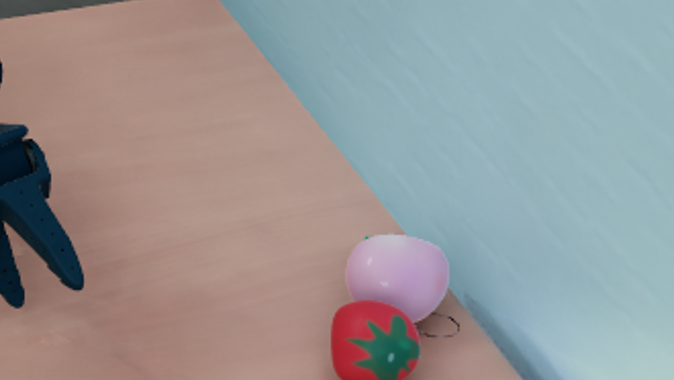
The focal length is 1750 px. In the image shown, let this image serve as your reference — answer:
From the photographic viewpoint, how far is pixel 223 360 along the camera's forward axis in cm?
102.5

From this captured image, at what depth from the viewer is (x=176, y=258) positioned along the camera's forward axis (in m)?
1.094

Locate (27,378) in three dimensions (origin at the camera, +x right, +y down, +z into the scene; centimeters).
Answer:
(-17.2, 10.6, 99.6)

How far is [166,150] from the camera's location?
118.2 cm

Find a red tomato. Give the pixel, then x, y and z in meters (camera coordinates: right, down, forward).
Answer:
[366, 344], at (0.017, 0.087, 0.993)

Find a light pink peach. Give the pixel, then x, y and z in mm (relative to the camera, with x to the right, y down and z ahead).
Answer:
(413, 260), at (45, 42, 1039)

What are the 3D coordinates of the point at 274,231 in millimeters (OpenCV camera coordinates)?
(-40, 27, 1126)

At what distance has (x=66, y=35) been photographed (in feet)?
4.187

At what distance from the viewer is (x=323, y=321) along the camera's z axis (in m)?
1.062

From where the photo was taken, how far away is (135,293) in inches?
41.89

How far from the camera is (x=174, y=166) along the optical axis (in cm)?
116.9

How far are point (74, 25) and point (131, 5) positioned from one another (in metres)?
0.052

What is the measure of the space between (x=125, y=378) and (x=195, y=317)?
67 mm

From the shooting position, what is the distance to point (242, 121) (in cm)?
121.8

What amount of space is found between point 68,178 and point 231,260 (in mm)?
126
